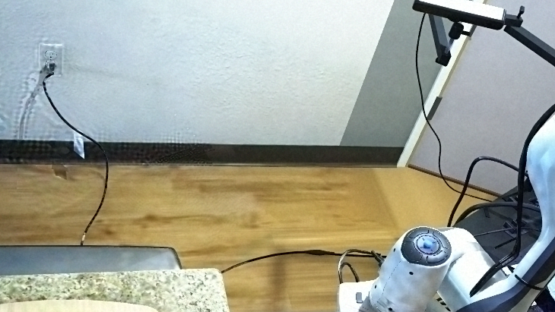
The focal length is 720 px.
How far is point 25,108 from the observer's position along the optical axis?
236.1 cm

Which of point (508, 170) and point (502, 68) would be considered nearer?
point (502, 68)

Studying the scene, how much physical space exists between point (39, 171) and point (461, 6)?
165.6cm

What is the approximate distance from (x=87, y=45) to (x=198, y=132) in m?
0.540

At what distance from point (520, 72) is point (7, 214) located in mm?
1837

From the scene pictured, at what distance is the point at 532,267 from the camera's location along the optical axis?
3.302 feet

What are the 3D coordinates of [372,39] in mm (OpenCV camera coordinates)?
(324, -399, 2481)

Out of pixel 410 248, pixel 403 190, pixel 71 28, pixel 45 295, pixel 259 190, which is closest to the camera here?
pixel 410 248

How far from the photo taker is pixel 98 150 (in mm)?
2556

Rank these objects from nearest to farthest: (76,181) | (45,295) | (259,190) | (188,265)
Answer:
(45,295)
(188,265)
(76,181)
(259,190)

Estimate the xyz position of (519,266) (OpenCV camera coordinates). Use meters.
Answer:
(0.339, 0.155, 1.021)

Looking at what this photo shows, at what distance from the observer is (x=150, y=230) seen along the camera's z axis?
7.920 ft

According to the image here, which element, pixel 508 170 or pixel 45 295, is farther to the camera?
pixel 508 170

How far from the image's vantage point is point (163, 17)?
2.240 meters

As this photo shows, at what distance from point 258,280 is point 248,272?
0.044 m

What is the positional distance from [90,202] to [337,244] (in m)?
0.880

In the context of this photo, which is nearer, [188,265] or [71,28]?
[71,28]

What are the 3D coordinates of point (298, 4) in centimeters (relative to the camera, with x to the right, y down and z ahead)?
(6.6, -48.4, 231.8)

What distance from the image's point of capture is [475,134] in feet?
9.198

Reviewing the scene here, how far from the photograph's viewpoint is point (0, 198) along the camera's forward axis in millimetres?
2369

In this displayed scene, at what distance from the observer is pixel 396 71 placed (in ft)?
8.555

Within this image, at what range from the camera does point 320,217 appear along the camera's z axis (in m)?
2.642

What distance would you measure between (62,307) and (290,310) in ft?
4.145
